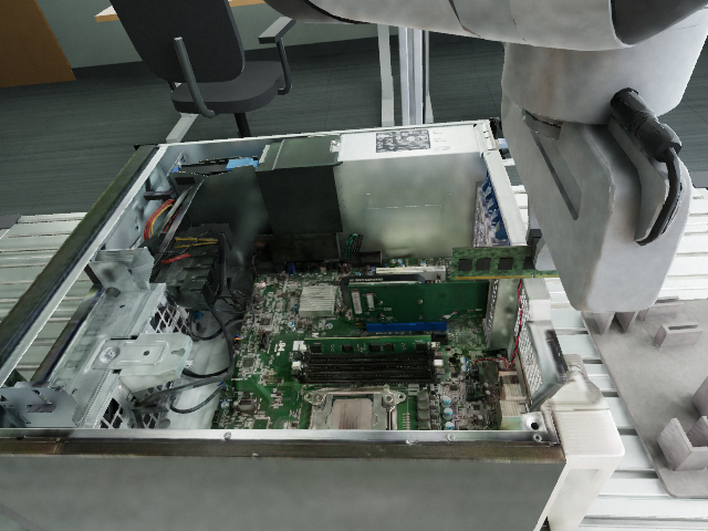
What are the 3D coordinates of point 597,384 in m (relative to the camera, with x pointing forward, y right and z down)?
(0.471, 0.251, 0.122)

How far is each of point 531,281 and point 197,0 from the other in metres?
1.727

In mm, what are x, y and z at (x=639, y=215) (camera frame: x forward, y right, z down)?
(187, 117, -21)

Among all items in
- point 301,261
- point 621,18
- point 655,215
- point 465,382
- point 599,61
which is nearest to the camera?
point 621,18

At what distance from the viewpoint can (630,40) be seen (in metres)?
0.130

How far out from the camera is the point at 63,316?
63.3cm

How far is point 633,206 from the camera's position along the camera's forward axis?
18.7cm

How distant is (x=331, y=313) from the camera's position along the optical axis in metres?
0.545

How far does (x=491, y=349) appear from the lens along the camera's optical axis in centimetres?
49.3

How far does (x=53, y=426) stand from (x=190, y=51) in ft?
5.736

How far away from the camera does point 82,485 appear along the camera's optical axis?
324 millimetres

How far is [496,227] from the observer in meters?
0.452

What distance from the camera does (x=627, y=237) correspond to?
193mm

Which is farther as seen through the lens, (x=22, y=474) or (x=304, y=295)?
(x=304, y=295)

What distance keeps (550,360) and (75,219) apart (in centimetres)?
83.1

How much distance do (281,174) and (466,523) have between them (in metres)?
0.392

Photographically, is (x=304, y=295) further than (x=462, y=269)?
Yes
